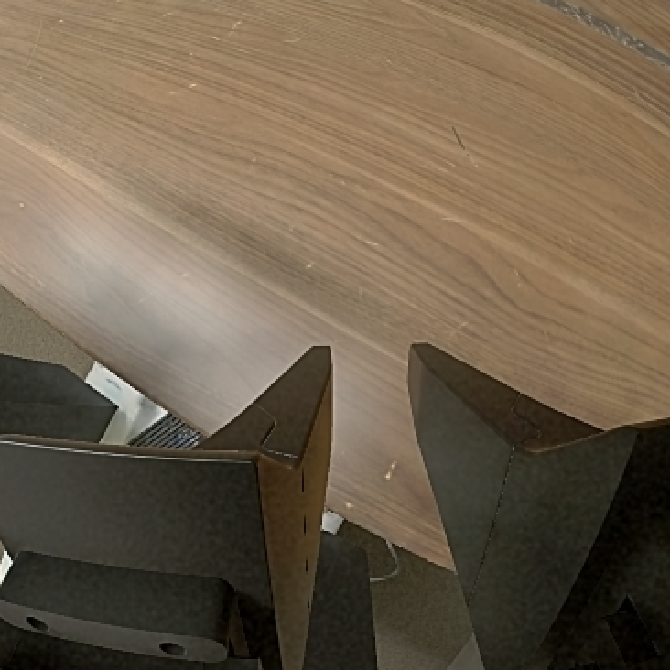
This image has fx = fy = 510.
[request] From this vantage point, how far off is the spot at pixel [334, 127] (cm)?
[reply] 35.8 centimeters.
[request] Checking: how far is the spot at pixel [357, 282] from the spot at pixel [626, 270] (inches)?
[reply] 8.1 inches.
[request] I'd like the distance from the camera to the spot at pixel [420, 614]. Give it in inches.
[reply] 44.3 inches.
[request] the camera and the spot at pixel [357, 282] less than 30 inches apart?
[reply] Yes.
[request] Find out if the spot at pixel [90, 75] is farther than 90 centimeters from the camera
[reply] No.
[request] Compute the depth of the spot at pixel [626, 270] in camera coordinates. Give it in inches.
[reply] 13.2 inches.
